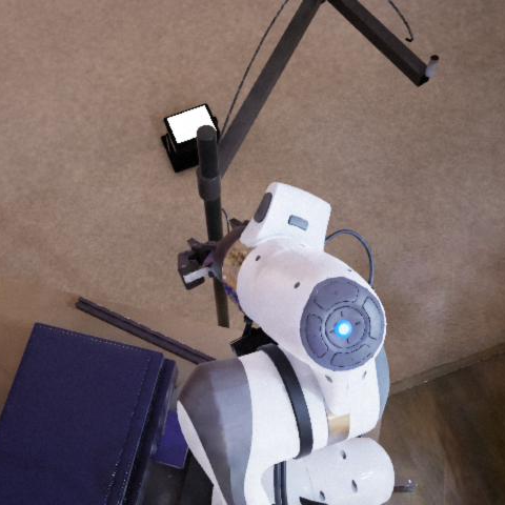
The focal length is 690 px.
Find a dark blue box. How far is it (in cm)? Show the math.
Location: (96, 395)
Edges: (2, 411), (140, 449)
Span in pixels = √((140 − 2)² + (449 − 411)²) = 143 px
Real span ≈ 29.2 cm
Depth = focal length × real span / span in pixels = 690 × 29.2 / 143 = 140.9 cm
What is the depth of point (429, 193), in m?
2.494
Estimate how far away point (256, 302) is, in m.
0.586
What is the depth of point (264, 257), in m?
0.613
